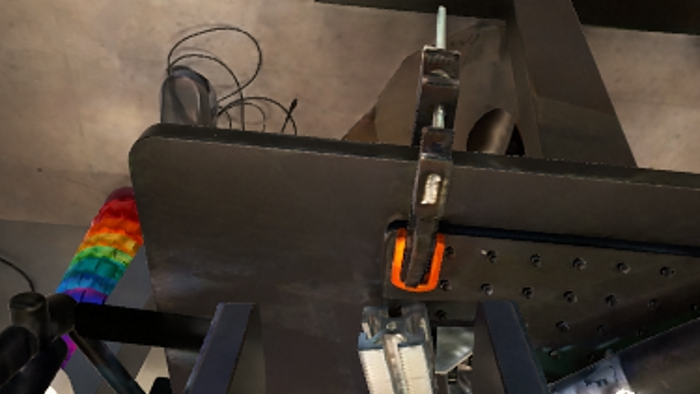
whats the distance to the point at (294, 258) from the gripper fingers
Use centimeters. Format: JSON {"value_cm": 31.1}
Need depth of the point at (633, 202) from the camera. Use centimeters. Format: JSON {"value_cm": 39.6}
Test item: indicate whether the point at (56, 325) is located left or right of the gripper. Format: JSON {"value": "left"}
